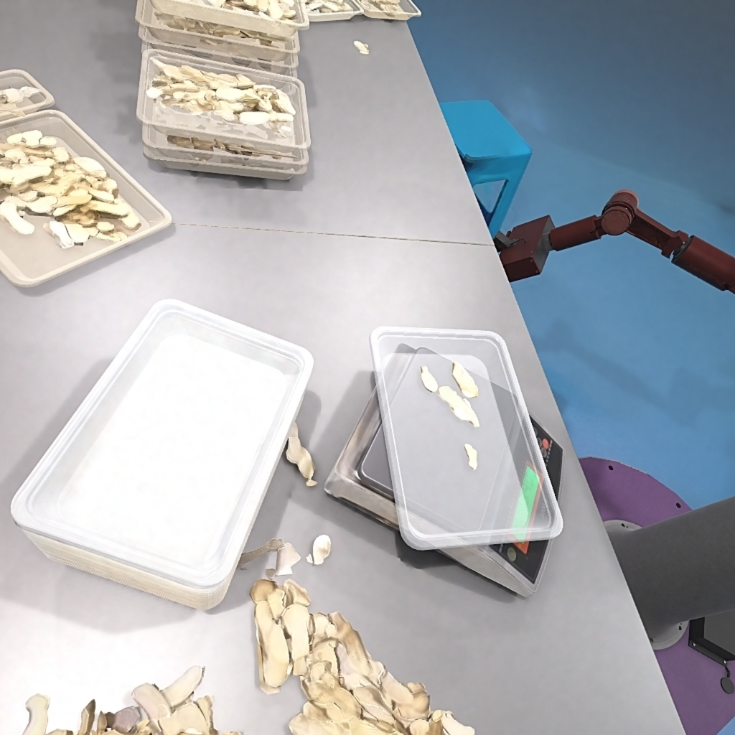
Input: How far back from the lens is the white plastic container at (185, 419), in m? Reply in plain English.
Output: Maybe 0.471 meters.
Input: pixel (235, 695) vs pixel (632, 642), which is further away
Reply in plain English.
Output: Pixel (632, 642) is the farther one.
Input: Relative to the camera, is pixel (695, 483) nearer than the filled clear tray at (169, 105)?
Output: no
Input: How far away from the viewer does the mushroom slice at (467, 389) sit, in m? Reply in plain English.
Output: Approximately 0.578 meters.
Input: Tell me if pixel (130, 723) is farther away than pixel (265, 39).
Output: no
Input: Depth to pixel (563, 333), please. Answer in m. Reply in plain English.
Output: Around 1.901 meters.
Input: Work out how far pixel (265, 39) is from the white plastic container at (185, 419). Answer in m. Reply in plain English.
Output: Close to 0.679 meters.
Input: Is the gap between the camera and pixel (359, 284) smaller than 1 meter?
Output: yes
